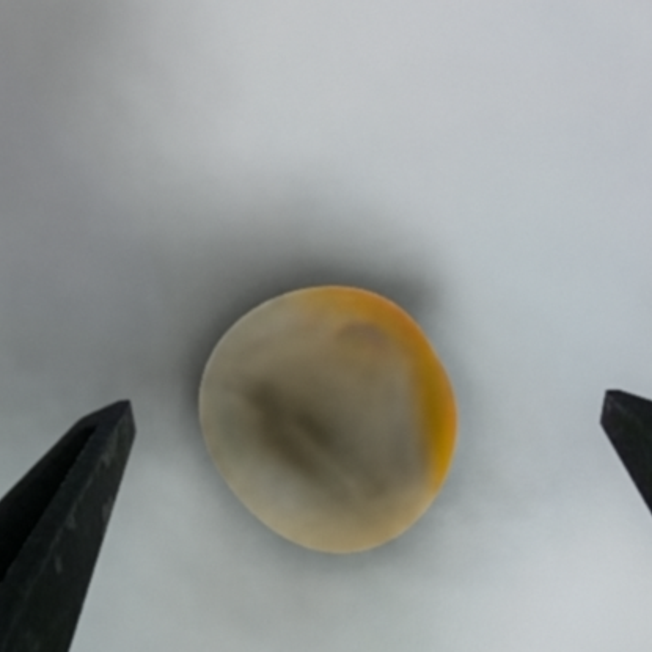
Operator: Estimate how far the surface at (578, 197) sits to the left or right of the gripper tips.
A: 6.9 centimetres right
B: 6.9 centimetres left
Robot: A: 6.9 centimetres right
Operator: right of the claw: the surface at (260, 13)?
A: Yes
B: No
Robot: B: No
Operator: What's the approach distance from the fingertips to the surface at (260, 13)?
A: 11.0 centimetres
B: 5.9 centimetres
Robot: A: 11.0 centimetres
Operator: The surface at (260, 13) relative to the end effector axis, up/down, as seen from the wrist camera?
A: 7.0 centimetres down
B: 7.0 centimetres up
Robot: B: 7.0 centimetres up
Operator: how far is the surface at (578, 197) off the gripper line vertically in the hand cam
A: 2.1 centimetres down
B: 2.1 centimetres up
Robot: B: 2.1 centimetres up
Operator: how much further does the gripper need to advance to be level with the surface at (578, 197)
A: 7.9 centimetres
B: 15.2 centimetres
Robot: A: 7.9 centimetres
